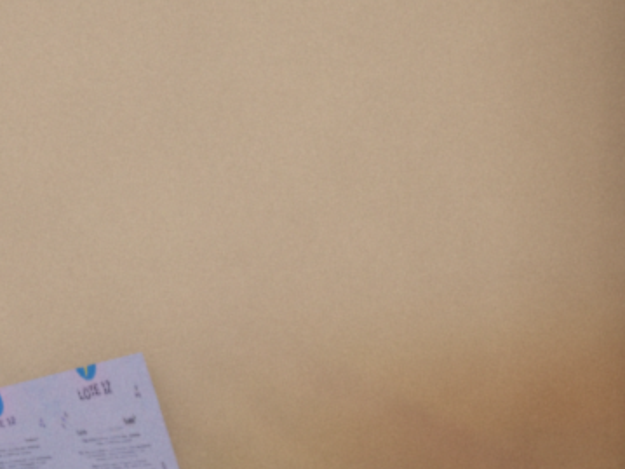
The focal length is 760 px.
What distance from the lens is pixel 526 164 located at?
2.481ft

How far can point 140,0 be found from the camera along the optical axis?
2.145ft

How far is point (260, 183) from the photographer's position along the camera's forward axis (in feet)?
2.338

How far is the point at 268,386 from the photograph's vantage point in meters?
0.772

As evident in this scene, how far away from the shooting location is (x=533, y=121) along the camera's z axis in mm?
745

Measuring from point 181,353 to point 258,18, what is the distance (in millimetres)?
317

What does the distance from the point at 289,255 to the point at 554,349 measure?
32.3 cm

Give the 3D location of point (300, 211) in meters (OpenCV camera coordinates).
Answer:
(-0.011, -0.019, 0.727)

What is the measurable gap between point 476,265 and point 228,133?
283mm

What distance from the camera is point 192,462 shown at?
0.780 metres

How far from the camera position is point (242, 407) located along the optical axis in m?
0.773

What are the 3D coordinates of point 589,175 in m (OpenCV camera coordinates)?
(0.282, -0.058, 0.772)

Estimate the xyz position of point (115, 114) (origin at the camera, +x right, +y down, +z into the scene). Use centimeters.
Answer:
(-16.7, -9.9, 67.3)

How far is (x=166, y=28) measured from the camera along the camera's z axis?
2.175ft

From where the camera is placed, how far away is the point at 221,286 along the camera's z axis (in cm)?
73.3
